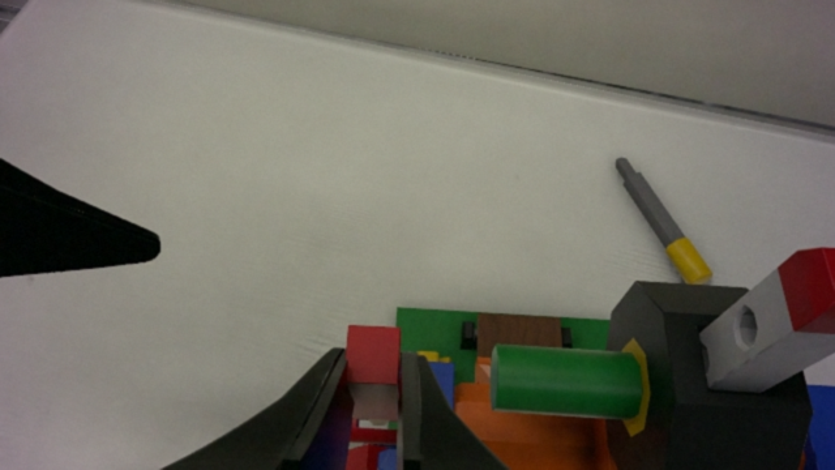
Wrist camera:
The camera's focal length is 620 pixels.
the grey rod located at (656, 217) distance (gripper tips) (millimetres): 379
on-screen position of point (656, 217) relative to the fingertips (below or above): above
